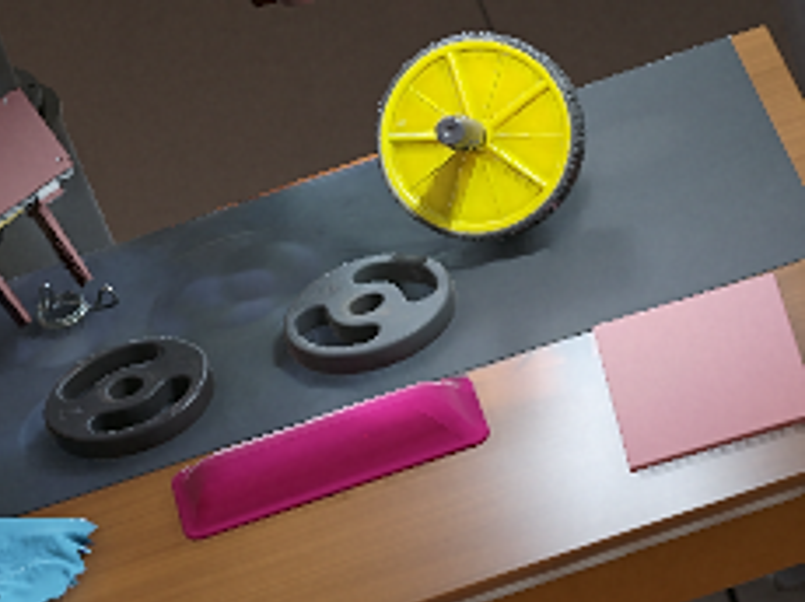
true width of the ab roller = 0.17 meters
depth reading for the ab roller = 4.10 meters
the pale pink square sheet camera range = 3.97 meters
